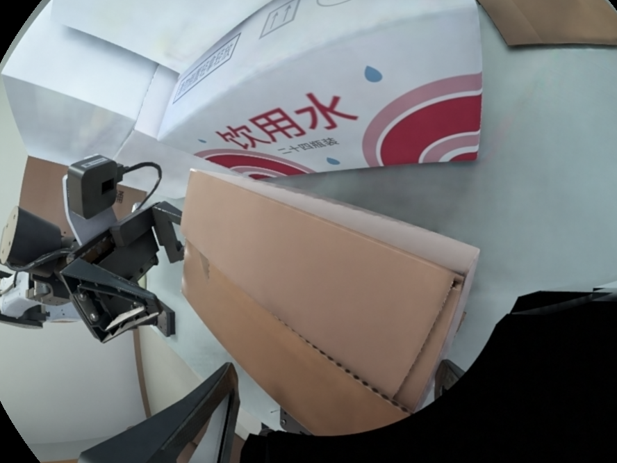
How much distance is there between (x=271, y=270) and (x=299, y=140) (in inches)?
6.45

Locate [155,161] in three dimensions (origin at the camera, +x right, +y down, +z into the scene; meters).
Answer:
(-0.252, -0.113, 0.353)

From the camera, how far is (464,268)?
76 mm

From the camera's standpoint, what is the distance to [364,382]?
0.085 metres

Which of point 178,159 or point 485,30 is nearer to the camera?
point 485,30

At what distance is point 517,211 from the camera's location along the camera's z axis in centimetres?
18.6

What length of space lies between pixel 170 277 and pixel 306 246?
0.630 meters

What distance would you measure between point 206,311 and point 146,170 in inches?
14.33

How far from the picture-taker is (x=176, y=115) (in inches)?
9.18

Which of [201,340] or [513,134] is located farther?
[201,340]

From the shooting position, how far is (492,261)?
7.78 inches

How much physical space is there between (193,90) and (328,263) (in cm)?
23.5

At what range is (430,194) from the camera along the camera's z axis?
0.803 ft

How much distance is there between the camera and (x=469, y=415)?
1.1 centimetres

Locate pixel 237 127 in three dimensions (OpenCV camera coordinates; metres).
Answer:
(-0.071, -0.101, 0.226)

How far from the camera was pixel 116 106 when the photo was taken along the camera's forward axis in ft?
0.733

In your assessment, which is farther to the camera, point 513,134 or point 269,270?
point 513,134
